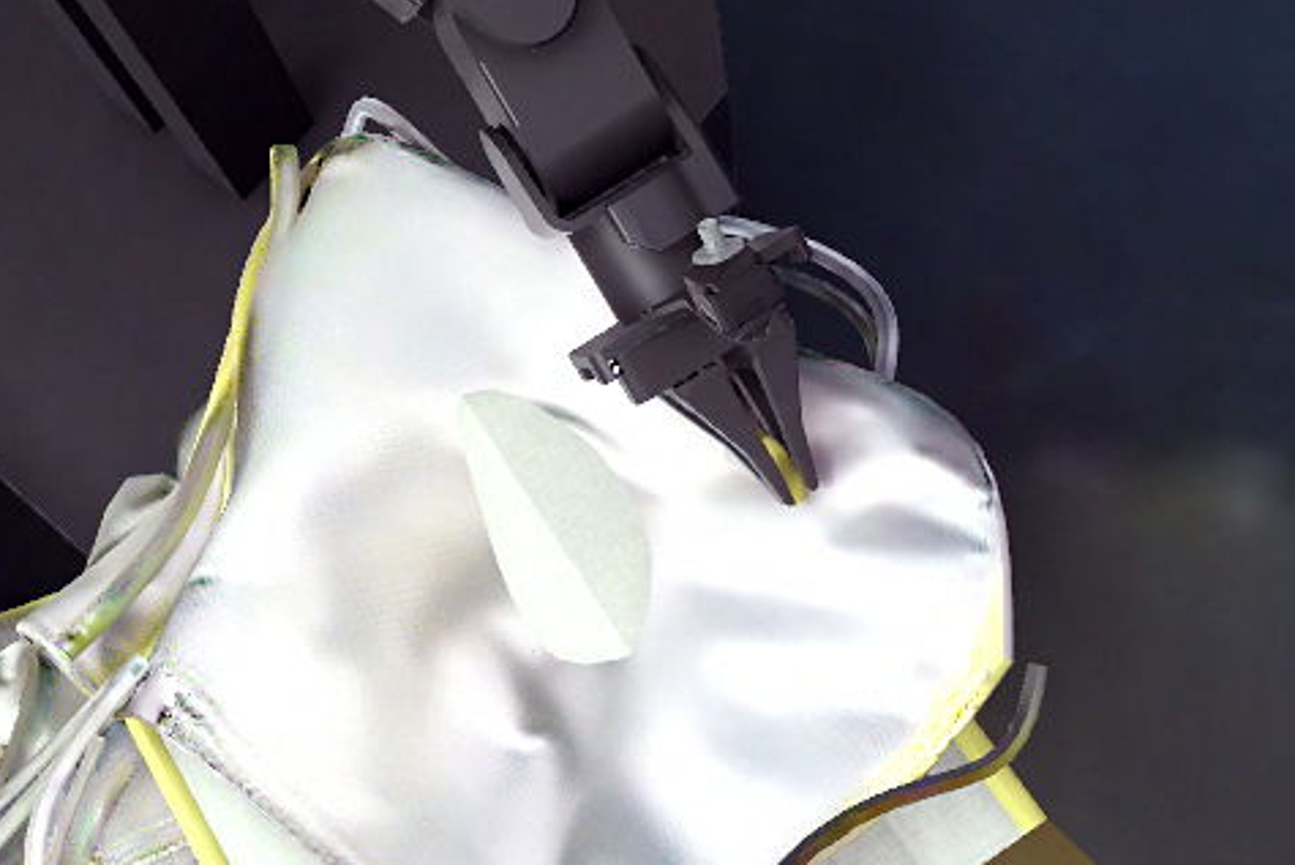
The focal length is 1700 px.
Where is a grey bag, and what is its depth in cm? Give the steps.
Position in the image: (552, 558)
Edge pixels: (524, 398), (607, 660)
Span in pixels = sqrt((607 - 524)^2 + (660 - 398)^2) = 275 px
Actual span ≈ 12.7 cm
Depth = focal length * actual span / span in pixels = 1700 * 12.7 / 275 = 78.5 cm
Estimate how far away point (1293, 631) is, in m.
1.29
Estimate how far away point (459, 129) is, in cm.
125.0
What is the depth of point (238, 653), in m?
0.74
